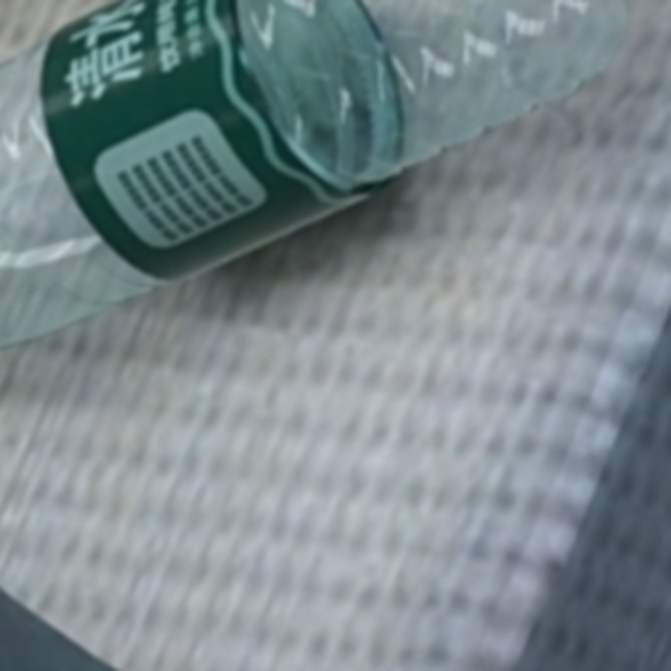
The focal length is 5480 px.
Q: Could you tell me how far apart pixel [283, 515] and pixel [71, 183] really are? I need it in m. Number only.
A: 0.084
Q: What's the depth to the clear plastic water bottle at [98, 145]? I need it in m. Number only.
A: 1.162
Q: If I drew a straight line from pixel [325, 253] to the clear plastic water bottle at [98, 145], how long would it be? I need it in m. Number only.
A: 0.060
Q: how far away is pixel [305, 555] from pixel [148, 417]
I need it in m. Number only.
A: 0.064
